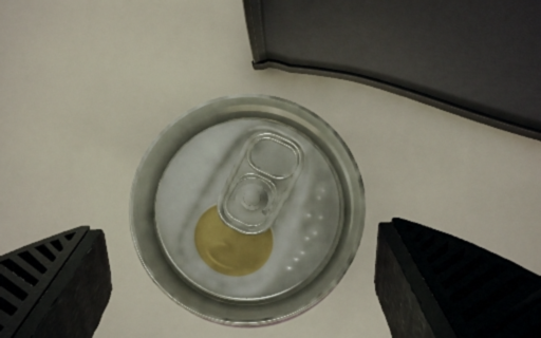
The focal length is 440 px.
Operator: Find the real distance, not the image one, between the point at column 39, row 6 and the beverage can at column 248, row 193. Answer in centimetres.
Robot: 27.4 cm
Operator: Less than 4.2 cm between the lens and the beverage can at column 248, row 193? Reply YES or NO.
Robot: NO
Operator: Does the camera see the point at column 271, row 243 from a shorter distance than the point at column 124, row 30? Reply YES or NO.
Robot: YES
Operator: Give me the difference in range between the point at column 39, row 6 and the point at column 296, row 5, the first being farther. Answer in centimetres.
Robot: 9.6 cm
